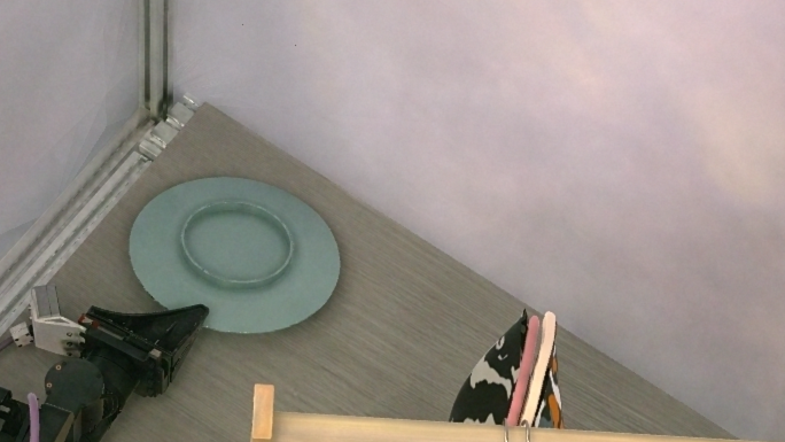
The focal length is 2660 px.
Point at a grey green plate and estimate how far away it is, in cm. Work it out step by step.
Position in the image: (232, 264)
Endpoints: (129, 237), (339, 272)
Size in pixels = sqrt((339 - 129)^2 + (272 - 237)^2) = 213 px
Physical size ≈ 22.0 cm
Distance from the camera = focal length * physical size / size in pixels = 2660 * 22.0 / 213 = 274.7 cm
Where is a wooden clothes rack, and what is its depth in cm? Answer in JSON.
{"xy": [489, 435], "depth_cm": 208.7}
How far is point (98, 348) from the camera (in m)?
2.64
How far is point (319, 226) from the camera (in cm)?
280.4
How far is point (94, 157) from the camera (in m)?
2.89
